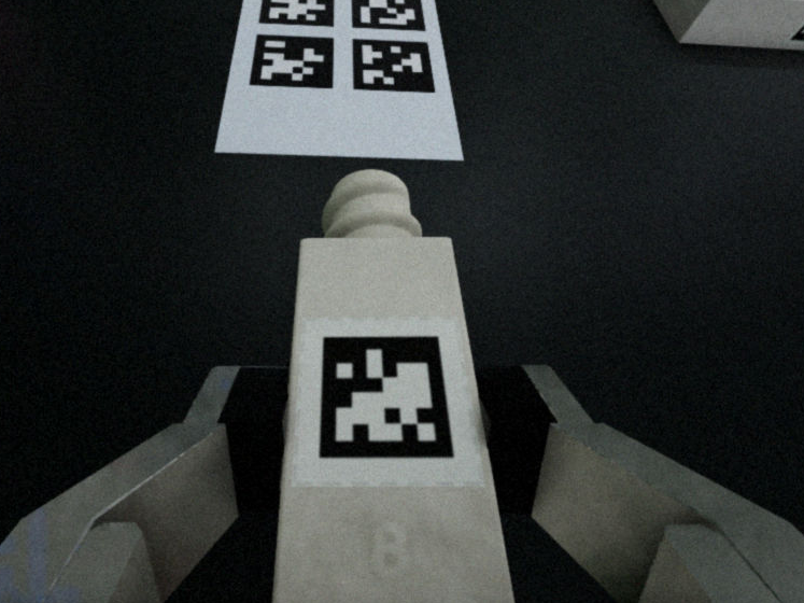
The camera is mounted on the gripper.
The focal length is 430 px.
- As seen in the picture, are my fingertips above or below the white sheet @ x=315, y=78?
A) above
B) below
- B
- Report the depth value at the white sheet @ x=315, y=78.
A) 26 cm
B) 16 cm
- A
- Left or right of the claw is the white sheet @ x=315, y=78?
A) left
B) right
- A
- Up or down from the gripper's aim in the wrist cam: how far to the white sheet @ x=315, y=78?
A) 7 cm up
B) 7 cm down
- A
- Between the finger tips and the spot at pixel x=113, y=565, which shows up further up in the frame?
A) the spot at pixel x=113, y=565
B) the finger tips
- B
